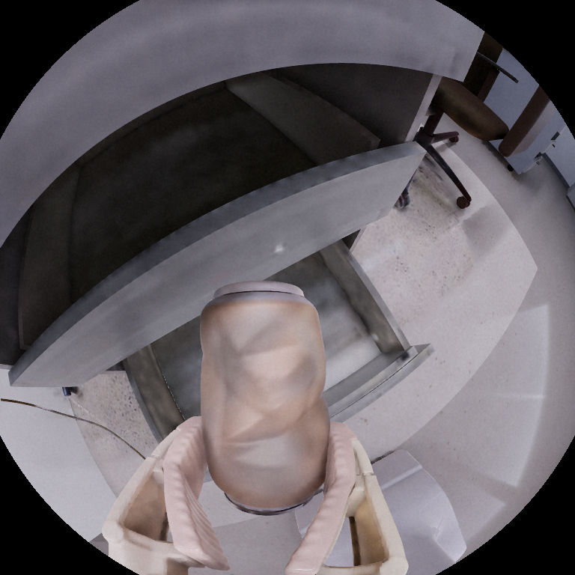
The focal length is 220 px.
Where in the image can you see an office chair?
(457, 107)

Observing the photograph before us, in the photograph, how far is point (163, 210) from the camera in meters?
0.298

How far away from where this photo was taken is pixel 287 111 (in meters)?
0.293

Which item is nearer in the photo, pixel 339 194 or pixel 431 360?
pixel 339 194

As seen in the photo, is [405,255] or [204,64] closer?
[204,64]

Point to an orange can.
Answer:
[268, 472]

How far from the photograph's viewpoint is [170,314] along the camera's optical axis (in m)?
0.221

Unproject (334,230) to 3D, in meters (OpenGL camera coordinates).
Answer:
(0.057, 0.070, -0.262)

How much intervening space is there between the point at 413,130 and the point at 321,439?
0.948 feet

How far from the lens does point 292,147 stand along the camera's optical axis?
1.099 feet

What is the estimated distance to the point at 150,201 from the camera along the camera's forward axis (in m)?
0.306

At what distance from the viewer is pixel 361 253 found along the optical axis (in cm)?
72.2

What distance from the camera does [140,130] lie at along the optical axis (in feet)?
1.276

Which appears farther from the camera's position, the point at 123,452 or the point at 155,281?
the point at 123,452

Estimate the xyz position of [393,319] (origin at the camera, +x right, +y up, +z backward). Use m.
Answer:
(0.196, -0.059, -0.378)

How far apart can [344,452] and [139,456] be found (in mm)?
876

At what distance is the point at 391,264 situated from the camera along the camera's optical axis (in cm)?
71.0

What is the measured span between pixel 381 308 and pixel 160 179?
1.531 ft

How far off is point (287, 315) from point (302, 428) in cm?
5.4
